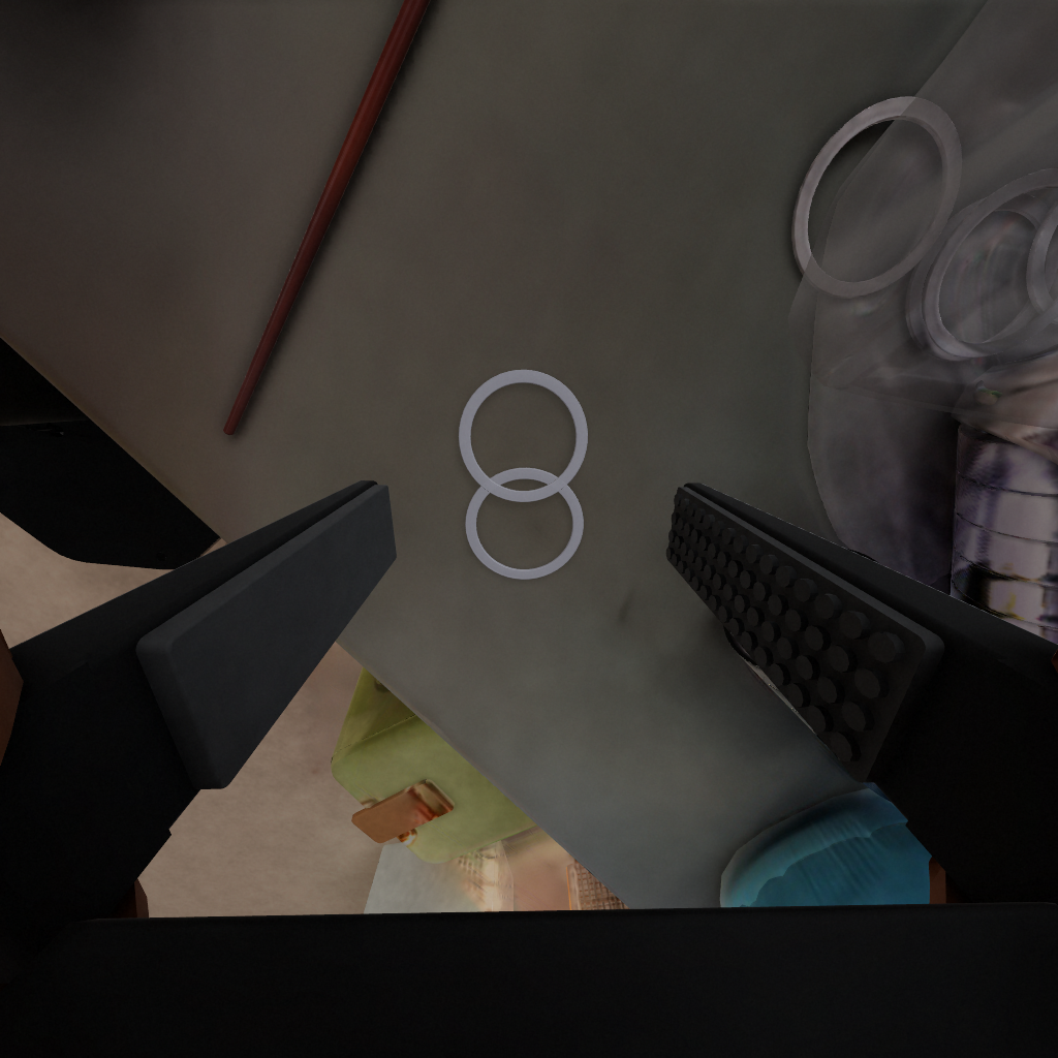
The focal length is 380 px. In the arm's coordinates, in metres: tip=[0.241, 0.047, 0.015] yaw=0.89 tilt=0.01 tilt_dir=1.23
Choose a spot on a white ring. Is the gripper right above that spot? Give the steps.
White ring: at (573, 406)
Going straight down, the gripper lands at: (525, 463)
Error right in the image ≈ 0.021 m
Error up in the image ≈ 0.026 m
Image right, in the arm's axes = (cos(yaw), sin(yaw)) = (cos(0.89), sin(0.89)) = (0.629, 0.777)
Image up, in the arm's axes = (-sin(yaw), cos(yaw)) = (-0.777, 0.629)
Move = error right × image right + error up × image up = 0.021 × (0.629, 0.777) + 0.026 × (-0.777, 0.629) = (-0.007, 0.033) m
Goal = tip + move = (0.241, 0.047) + (-0.007, 0.033) = (0.234, 0.080) m
Length of the move = √((-0.007)² + 0.033²) = 0.034 m
Lined up (within 0.02 m)? 0.034 ≥ 0.02, so no
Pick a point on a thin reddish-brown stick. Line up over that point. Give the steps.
Thin reddish-brown stick: at (387, 74)
Going straight down, the gripper lands at: (525, 463)
Error right in the image ≈ -0.049 m
Error up in the image ≈ 0.132 m
Image right, in the arm's axes = (cos(yaw), sin(yaw)) = (cos(0.89), sin(0.89)) = (0.629, 0.777)
Image up, in the arm's axes = (-sin(yaw), cos(yaw)) = (-0.777, 0.629)
Move = error right × image right + error up × image up = -0.049 × (0.629, 0.777) + 0.132 × (-0.777, 0.629) = (-0.133, 0.045) m
Goal = tip + move = (0.241, 0.047) + (-0.133, 0.045) = (0.108, 0.092) m
Length of the move = √((-0.133)² + 0.045²) = 0.140 m
Lined up already (within 0.02 m)? 0.140 ≥ 0.02, so no
